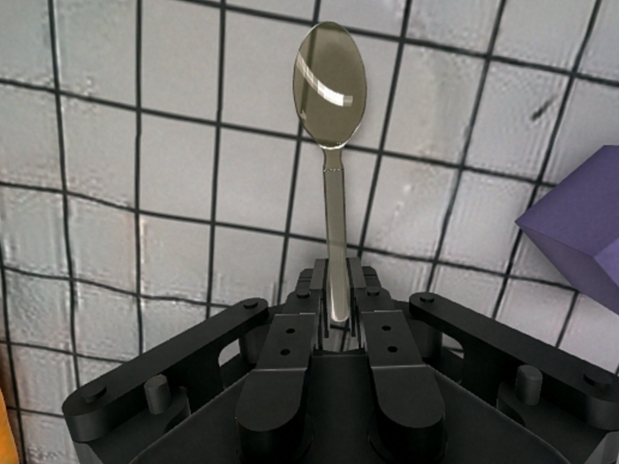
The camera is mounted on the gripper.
The straight-line distance between the spot at (223, 133) and the clear grey spoon at pixel (330, 118) is five centimetres.
From the viewpoint, the spot at (131, 369) is farther than the spot at (304, 420) by approximately two centimetres.
From the lens, the clear grey spoon at pixel (330, 118) is about fourteen centimetres away.
From where the picture was taken, the spot at (439, 265) is about sixteen centimetres away.
Of the spot at (85, 155) and the spot at (48, 350), the one in front from the camera's view is the spot at (85, 155).
The depth of the spot at (223, 133) is fifteen centimetres.
